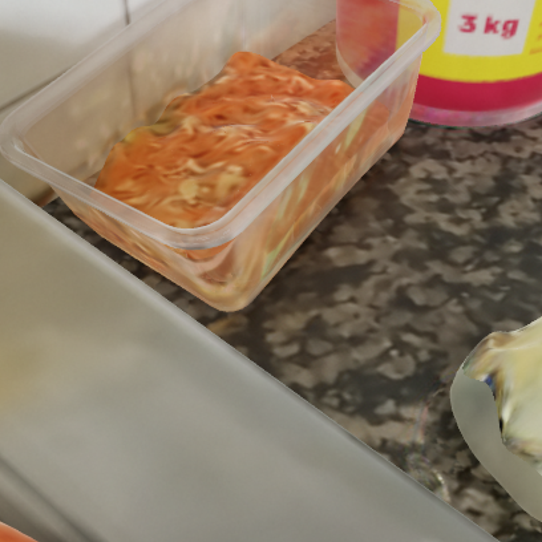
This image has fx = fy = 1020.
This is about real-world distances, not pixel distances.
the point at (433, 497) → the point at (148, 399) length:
72 mm
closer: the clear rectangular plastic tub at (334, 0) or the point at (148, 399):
the point at (148, 399)
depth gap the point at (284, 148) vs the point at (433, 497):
301 mm
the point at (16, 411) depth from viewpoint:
247 mm
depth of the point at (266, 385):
252 mm
